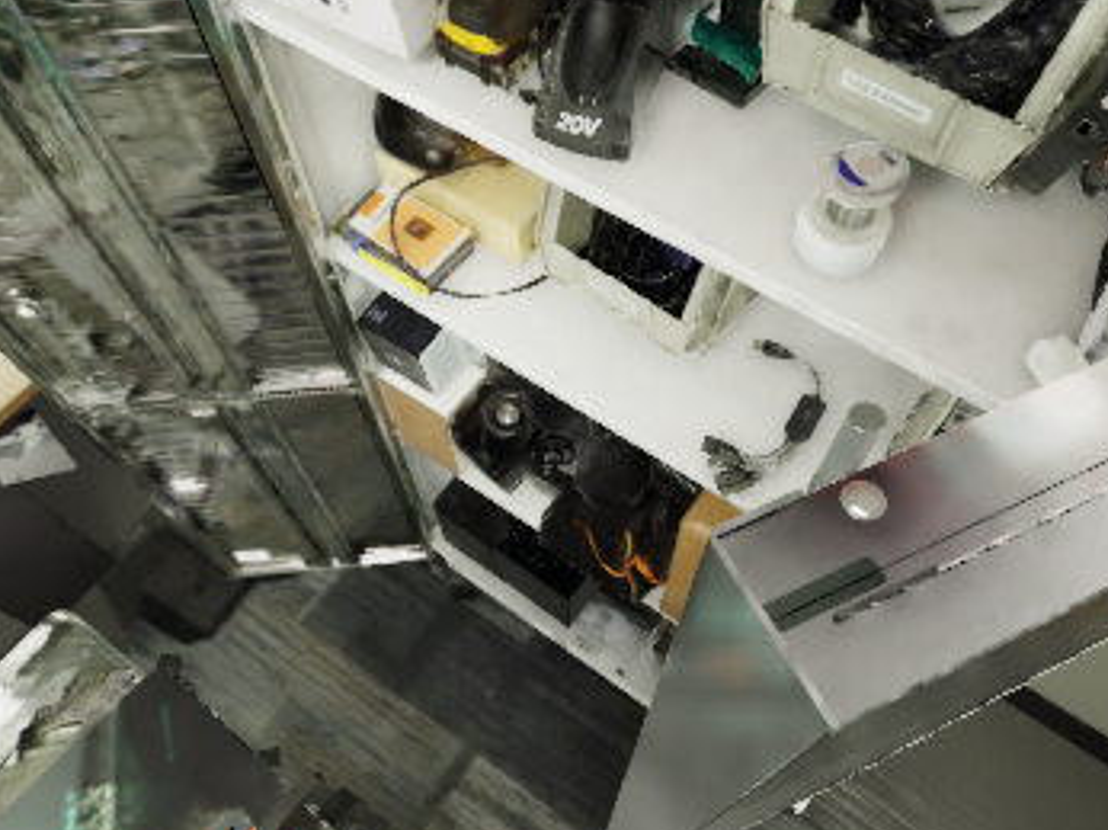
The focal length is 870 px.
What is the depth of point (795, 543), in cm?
10.7
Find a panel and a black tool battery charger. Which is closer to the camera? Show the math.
Panel: pixel (965, 584), depth: about 10.4 cm
Black tool battery charger: pixel (574, 116), depth: about 66.2 cm
Depths: 10.4 < 66.2
Answer: panel
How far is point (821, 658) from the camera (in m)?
0.101
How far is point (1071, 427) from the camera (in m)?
0.113
